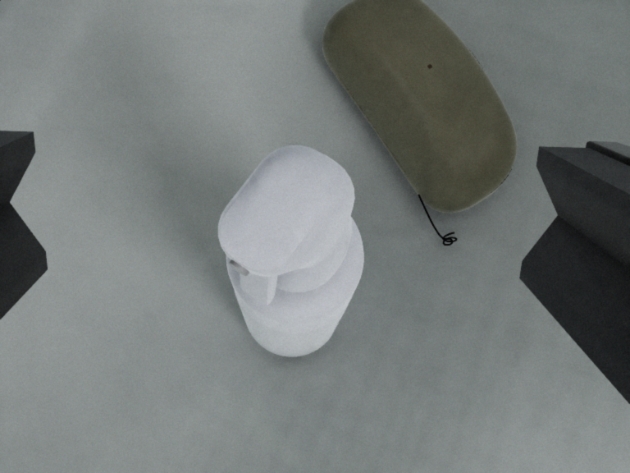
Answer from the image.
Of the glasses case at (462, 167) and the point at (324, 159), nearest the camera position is the point at (324, 159).
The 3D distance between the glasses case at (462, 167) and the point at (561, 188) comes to 324 mm.
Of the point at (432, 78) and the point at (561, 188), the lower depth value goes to the point at (561, 188).
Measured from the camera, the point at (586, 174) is 81 mm away.
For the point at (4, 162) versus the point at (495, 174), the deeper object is the point at (495, 174).
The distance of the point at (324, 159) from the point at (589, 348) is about 141 mm.
